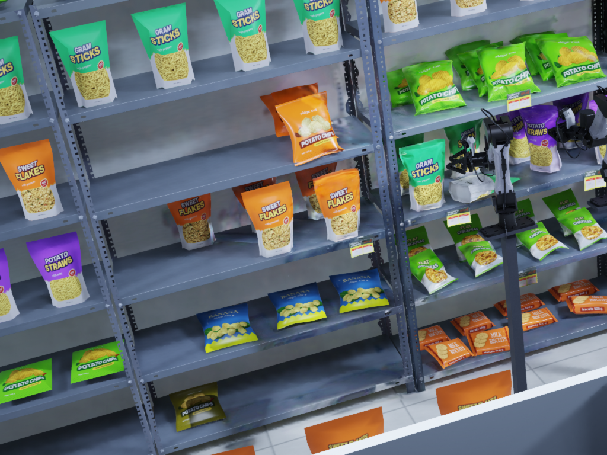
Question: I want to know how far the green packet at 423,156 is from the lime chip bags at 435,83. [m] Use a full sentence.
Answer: Going straight from the green packet at 423,156 to the lime chip bags at 435,83 covers 0.30 m.

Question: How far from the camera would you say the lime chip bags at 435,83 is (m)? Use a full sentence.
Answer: From where the picture was taken, the lime chip bags at 435,83 are about 3.61 m away.

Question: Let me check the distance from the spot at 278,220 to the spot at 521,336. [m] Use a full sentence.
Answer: Measured in 3D, the distance from the spot at 278,220 to the spot at 521,336 is 1.08 m.

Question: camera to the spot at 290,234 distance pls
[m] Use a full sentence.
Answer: From the look of it, the spot at 290,234 is 3.56 m from the camera.

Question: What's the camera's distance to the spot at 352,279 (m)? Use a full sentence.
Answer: The scene depth at the spot at 352,279 is 3.90 m.

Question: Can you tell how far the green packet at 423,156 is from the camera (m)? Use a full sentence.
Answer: The green packet at 423,156 sits 3.60 m from the camera.

